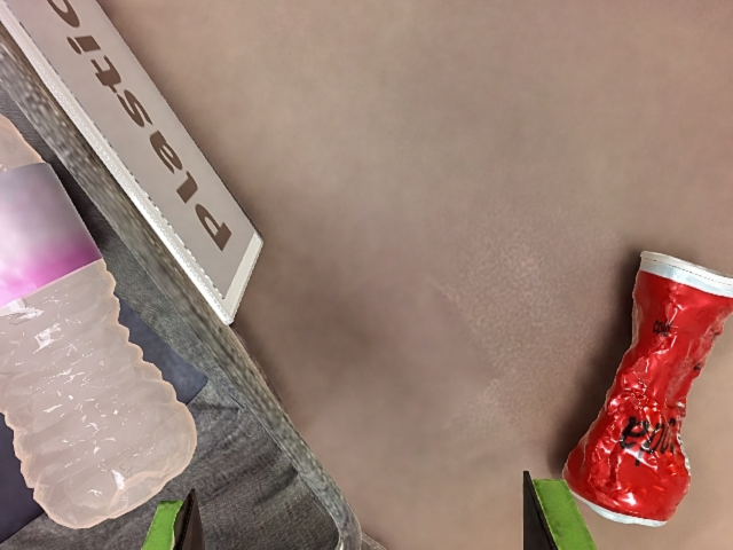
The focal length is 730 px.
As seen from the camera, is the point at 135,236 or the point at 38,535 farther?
the point at 38,535

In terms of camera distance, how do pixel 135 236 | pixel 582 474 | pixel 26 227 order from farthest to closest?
pixel 582 474, pixel 26 227, pixel 135 236

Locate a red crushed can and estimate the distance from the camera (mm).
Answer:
(680, 331), 328 mm

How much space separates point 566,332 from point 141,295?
20.3 cm

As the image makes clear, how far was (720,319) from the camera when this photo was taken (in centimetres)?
33.3

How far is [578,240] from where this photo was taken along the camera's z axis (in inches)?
13.84

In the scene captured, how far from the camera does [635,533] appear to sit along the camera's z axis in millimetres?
404

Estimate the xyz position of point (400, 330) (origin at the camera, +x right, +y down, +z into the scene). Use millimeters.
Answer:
(15, 25, 329)

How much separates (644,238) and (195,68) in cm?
23.0

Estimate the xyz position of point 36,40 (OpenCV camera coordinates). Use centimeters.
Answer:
(-8.9, -6.3, 19.6)

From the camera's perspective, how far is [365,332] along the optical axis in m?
0.324

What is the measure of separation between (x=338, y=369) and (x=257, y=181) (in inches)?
3.57

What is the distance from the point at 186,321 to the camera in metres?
0.190

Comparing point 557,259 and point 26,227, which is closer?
point 26,227

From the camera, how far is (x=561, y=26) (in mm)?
325

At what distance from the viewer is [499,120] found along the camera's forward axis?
0.324 meters

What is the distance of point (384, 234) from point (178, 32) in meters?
0.116

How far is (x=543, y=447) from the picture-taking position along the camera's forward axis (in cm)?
37.0

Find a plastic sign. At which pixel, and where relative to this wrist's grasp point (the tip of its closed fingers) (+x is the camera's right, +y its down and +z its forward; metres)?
(76, 49), offset (-0.086, -0.119, 0.059)
